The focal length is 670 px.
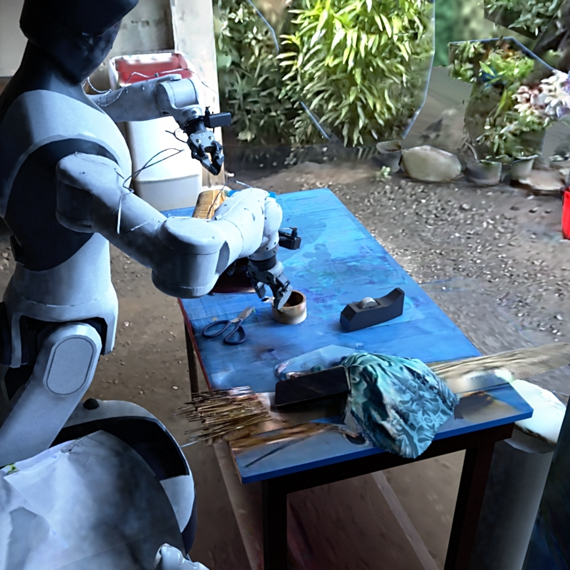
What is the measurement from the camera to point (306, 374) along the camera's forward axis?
138.6cm

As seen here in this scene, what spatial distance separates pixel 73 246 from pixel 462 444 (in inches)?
35.91

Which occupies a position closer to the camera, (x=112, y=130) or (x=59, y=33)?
(x=59, y=33)

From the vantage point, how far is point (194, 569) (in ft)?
3.683

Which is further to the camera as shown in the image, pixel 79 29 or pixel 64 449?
pixel 64 449

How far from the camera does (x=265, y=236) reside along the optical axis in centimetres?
135.5

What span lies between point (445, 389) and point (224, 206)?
585 mm

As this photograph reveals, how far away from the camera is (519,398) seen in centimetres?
137.7

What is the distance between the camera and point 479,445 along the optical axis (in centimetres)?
140.0

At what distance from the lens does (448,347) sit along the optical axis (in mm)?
1530

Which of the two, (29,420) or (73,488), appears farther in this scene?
(29,420)

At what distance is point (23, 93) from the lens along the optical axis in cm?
128.5

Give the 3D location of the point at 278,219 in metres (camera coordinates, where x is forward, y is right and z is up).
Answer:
(1.355, -0.014, 0.132)

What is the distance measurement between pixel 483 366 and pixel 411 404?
226 millimetres

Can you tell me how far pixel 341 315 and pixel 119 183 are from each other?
64.1 centimetres

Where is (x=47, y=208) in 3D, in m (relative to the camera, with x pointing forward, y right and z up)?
(1.340, -0.474, 0.153)

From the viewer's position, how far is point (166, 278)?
105.9cm
